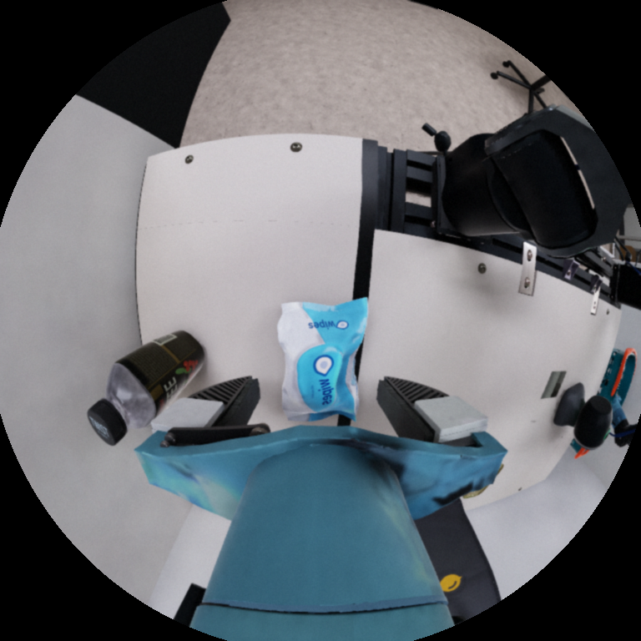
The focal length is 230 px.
what depth is the black barcode scanner at <567, 401> at
Use cm. Round it.
26 cm.
What is the distance between the camera and point <315, 73>, in cm? Round it.
73 cm.
How far off is the dark bottle at <155, 388> from whoever took this picture, in cm? Round it.
16 cm.
Point <522, 198> — depth, in cm? Round it.
10 cm.
Give me the range from the camera to point <234, 417>. Use cm. Round it.
12 cm.
